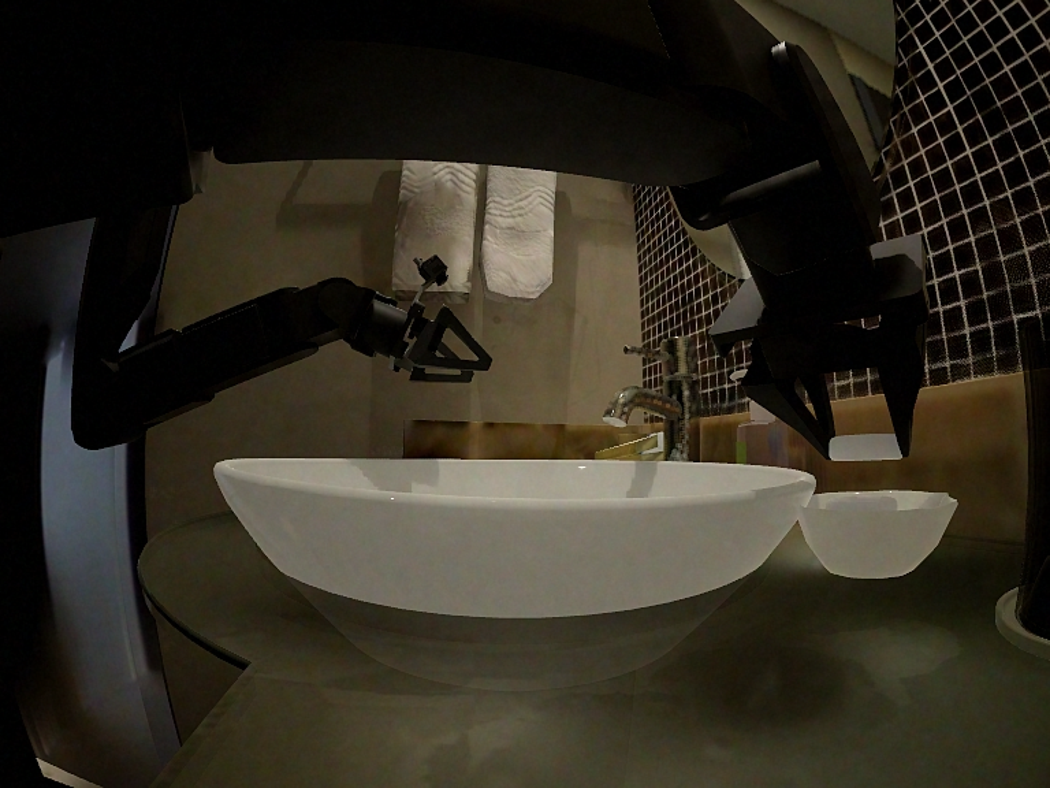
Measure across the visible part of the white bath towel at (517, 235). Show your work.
Real span ≈ 11.5 cm
Edges: (481, 233), (553, 237)
Span in the image = √((553 − 481)² + (237 − 233)²) = 72 px
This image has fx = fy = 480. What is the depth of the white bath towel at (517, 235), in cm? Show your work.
Distance from the camera = focal length × real span / span in the image = 480 × 11.5 / 72 = 76.7 cm
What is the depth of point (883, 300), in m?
0.141
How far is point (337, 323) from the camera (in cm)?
48.1
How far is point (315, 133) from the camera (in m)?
0.090
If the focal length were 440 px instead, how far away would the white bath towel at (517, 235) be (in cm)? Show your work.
Distance from the camera = focal length × real span / span in the image = 440 × 11.5 / 72 = 70.3 cm
